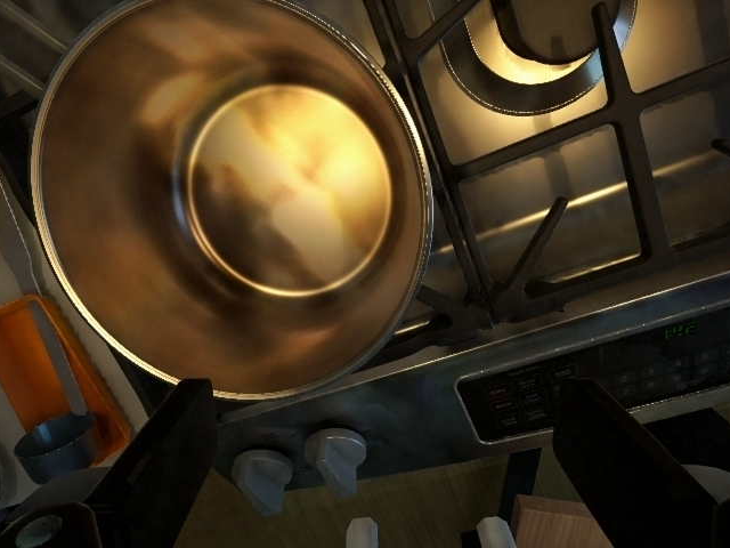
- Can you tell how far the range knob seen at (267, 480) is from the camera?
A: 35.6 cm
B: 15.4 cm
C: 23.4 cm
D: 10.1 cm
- A
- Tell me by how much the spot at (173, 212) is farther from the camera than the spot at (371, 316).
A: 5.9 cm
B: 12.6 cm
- A
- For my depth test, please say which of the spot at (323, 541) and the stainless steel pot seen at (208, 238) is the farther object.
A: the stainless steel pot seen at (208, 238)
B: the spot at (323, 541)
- B
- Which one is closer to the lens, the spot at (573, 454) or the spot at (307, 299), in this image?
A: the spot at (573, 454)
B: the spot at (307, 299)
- A
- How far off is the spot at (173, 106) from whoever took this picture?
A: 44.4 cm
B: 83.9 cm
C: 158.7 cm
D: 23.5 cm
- D
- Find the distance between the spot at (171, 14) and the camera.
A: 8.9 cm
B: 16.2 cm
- B
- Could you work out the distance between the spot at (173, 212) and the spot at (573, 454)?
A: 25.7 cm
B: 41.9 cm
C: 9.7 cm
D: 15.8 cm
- A
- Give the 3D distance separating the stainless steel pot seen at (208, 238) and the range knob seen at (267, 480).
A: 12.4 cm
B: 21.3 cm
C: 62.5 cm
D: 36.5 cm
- B
